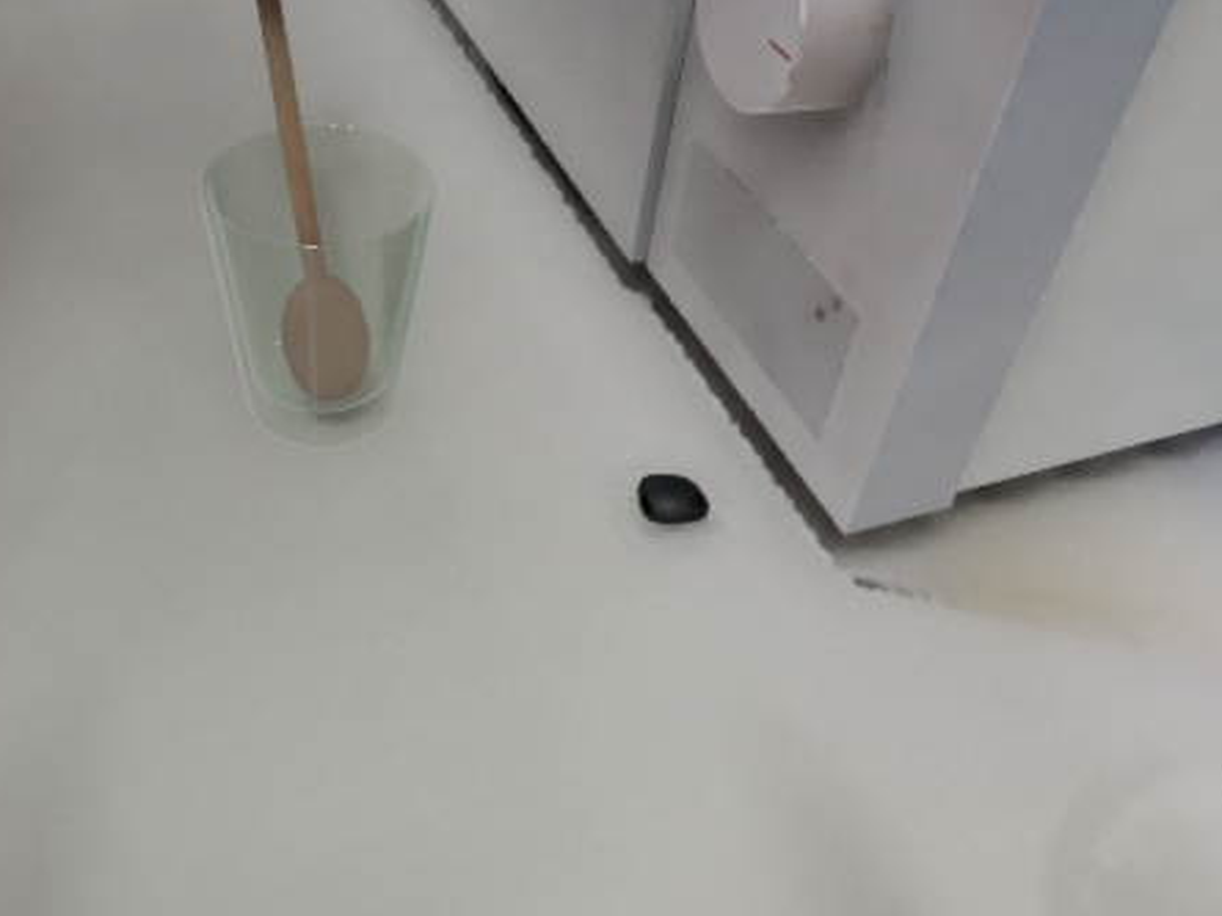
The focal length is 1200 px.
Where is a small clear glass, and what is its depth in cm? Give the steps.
Position in the image: (302, 335)
Opposite edges: (302, 124), (373, 432)
Size in pixels = √((373 − 302)² + (432 − 124)²) = 316 px
Actual size ≈ 7.0 cm
Depth = focal length × actual size / size in pixels = 1200 × 7.0 / 316 = 26.6 cm
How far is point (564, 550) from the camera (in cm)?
25.5
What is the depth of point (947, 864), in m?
0.207
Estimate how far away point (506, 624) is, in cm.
23.8
